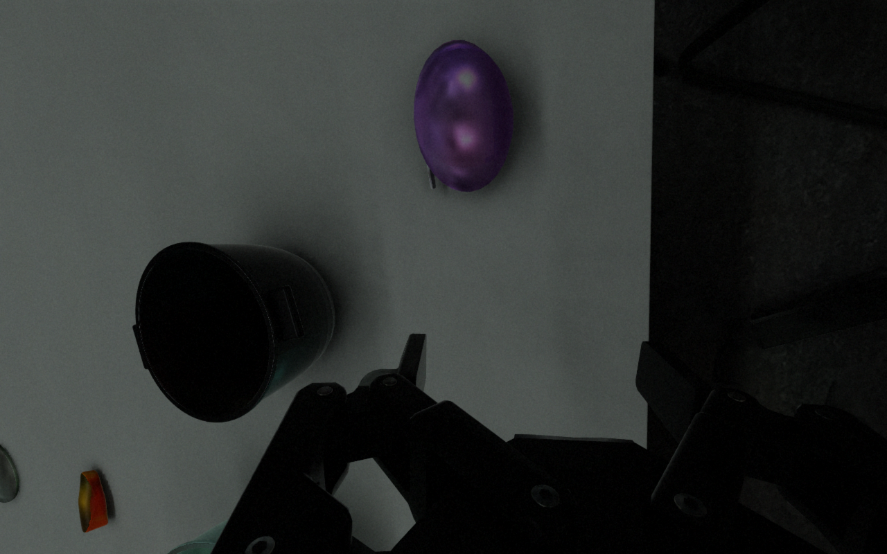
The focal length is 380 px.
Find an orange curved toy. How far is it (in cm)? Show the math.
Position in the image: (91, 496)
Opposite edges: (88, 470), (95, 529)
Size in pixels = √((95 - 88)² + (529 - 470)²) = 59 px
Real size ≈ 6.5 cm
Depth = focal length · real size / size in pixels = 380 · 6.5 / 59 = 41.9 cm
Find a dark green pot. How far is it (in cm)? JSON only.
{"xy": [229, 361], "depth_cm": 31.0}
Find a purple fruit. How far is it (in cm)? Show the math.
Position in the image: (463, 143)
Opposite edges: (413, 115), (513, 115)
Size in pixels = 513 - 413 = 100 px
Real size ≈ 5.7 cm
Depth = focal length · real size / size in pixels = 380 · 5.7 / 100 = 21.7 cm
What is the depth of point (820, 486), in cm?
10.2
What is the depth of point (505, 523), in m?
0.07
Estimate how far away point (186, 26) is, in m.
0.31
